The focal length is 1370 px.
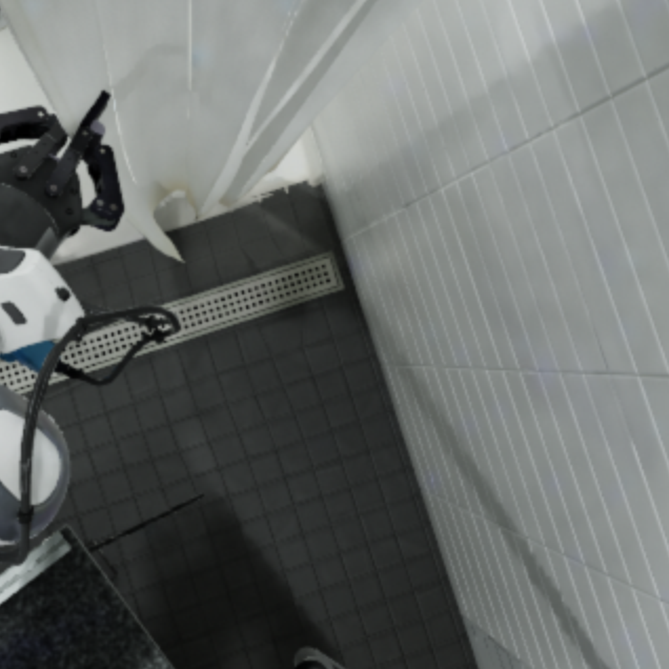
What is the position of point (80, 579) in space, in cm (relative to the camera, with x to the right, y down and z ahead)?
(-29.7, 28.4, 162.7)

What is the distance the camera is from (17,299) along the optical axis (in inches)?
34.27

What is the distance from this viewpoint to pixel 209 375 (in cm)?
240.7

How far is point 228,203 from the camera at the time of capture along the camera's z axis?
7.581 ft

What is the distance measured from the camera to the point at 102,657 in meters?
1.63

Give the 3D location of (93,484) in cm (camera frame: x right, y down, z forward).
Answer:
(-41.5, 25.7, 237.9)

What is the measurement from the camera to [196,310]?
2.40 meters

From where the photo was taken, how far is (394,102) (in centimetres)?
173.2

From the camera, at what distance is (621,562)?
1452 mm

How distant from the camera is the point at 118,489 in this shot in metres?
2.39

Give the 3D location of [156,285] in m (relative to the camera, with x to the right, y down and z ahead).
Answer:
(-0.312, -0.087, 2.390)

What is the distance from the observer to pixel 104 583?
1631 millimetres

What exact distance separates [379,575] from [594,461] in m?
1.08
